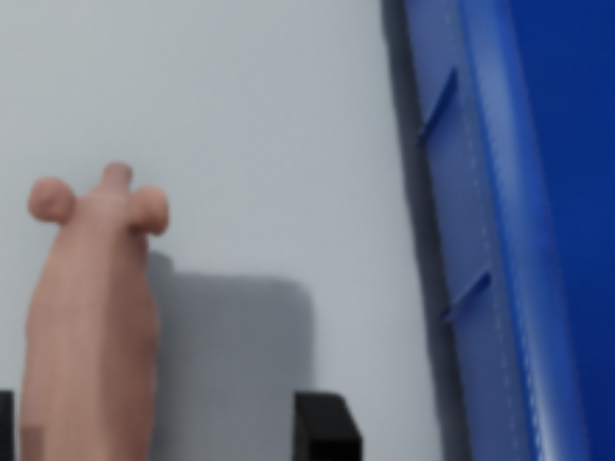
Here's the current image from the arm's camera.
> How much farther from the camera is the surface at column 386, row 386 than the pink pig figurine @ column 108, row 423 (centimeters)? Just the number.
5.8
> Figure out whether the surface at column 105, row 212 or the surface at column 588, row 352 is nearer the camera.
surface at column 105, row 212
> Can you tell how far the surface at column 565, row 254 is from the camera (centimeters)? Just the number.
26.9
